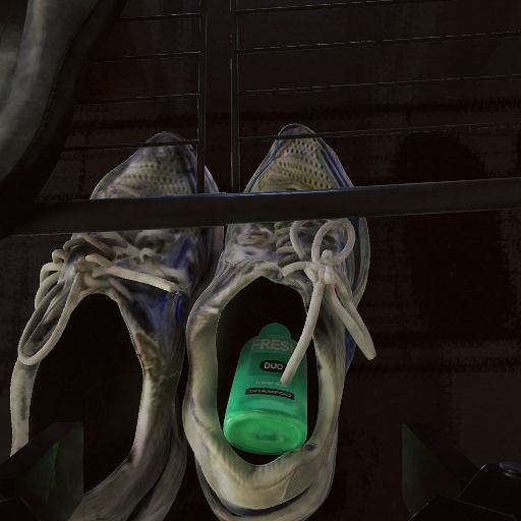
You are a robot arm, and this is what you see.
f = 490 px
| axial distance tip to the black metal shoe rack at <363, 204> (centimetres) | 8 |
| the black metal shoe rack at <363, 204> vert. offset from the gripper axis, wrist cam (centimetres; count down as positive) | -8 |
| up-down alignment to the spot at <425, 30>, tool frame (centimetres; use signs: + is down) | -27 |
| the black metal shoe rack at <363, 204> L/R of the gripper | right |
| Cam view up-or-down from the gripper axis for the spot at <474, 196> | up |
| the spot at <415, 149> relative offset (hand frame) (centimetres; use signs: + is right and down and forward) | 13, -15, 26 |
